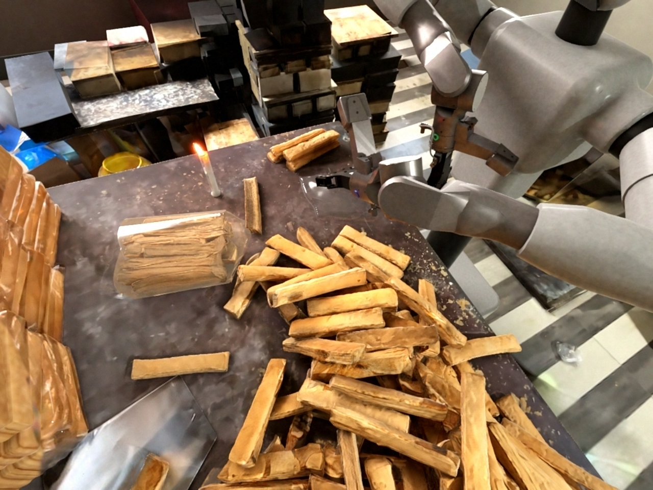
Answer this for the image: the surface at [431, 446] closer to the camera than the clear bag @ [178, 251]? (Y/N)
Y.
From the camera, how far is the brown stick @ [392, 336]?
Approximately 56.3 cm.
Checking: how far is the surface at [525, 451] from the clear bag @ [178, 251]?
Approximately 73.5 cm.
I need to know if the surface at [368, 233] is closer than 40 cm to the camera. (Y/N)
N.
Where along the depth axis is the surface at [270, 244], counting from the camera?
Approximately 76.5 cm.
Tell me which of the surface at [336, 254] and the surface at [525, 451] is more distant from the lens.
The surface at [336, 254].
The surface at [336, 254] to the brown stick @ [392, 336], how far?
Approximately 25.0 cm.
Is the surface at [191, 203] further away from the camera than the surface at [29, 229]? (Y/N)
Y.
